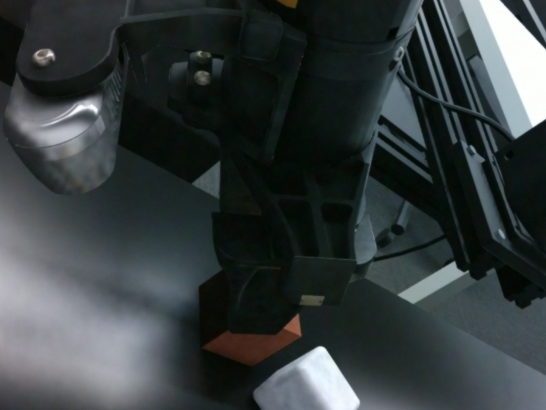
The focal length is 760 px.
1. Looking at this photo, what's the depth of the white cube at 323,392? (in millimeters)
The camera is 344 millimetres from the white cube at 323,392.
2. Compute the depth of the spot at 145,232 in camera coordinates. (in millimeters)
Depth: 370 millimetres.
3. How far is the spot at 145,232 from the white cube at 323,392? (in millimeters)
Close to 113 millimetres.
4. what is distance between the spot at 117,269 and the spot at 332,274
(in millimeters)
Best guess: 145 millimetres.
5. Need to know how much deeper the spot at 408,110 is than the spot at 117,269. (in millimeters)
Estimated 364 millimetres.
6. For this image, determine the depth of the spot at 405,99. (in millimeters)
It's about 718 millimetres away.
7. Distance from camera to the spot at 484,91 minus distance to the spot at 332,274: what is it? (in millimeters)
Around 1786 millimetres deeper.
